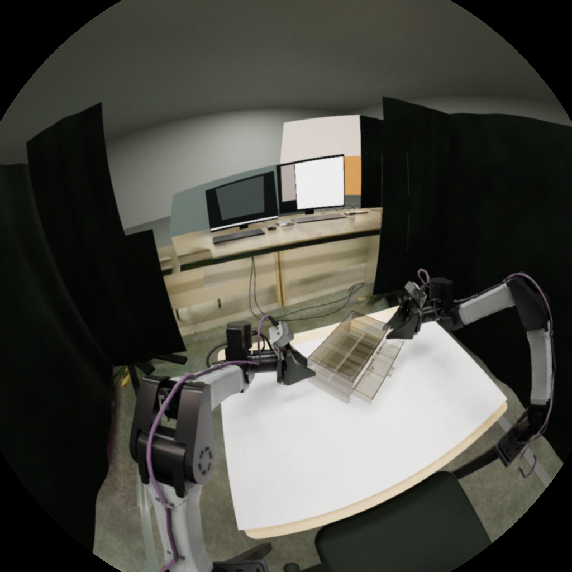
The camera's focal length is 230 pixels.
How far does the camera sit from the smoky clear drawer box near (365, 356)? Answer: about 0.532 m
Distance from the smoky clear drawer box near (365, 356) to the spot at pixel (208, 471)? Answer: about 0.447 m
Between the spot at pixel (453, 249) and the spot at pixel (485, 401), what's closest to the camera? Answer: the spot at pixel (485, 401)
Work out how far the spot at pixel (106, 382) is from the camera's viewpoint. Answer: about 1.255 m
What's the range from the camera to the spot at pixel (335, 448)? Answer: about 0.423 m
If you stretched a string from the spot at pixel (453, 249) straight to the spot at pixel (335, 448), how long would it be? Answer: about 1.683 m
